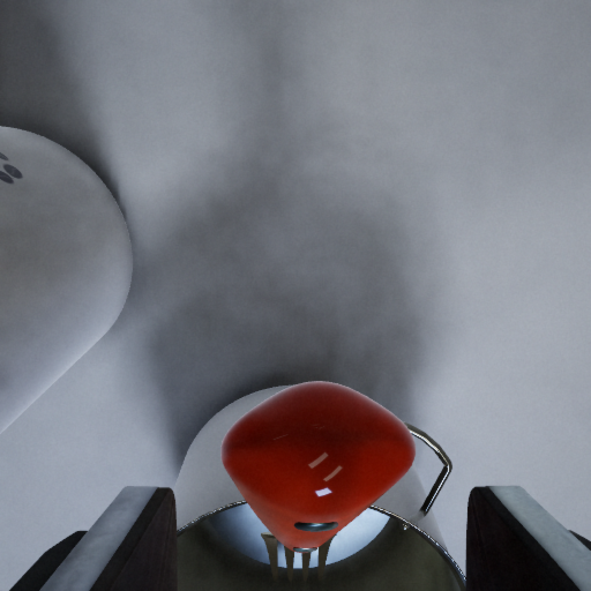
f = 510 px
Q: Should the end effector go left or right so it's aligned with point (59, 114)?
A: Left.
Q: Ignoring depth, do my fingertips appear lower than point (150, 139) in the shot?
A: Yes.
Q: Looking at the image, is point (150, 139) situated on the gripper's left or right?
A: Left.
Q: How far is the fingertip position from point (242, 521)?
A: About 5.4 in.
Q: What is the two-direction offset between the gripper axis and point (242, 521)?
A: Left 1.0 in, down 2.3 in.
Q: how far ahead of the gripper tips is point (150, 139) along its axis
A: About 3.6 in.
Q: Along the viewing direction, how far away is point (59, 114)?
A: About 6.4 in.
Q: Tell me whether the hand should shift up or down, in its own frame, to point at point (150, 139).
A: Up.
